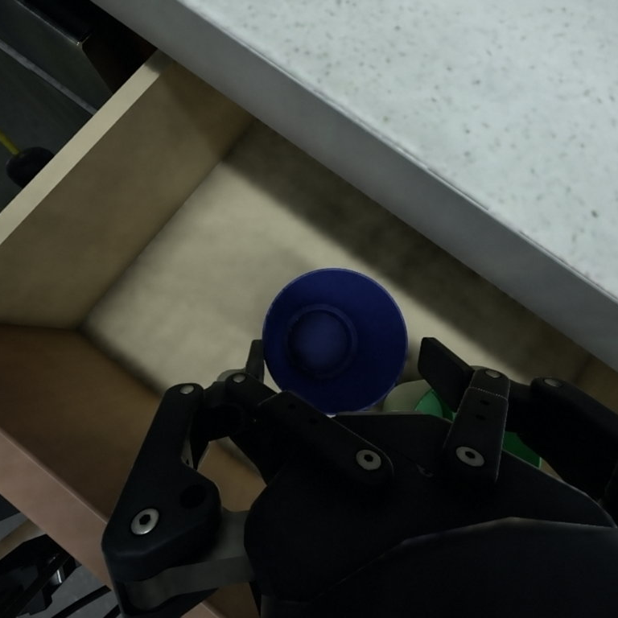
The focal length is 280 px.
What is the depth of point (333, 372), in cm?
20.7
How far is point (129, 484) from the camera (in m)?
0.068
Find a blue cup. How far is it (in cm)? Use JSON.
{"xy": [343, 365], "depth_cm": 20.8}
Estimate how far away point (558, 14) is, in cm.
10.2
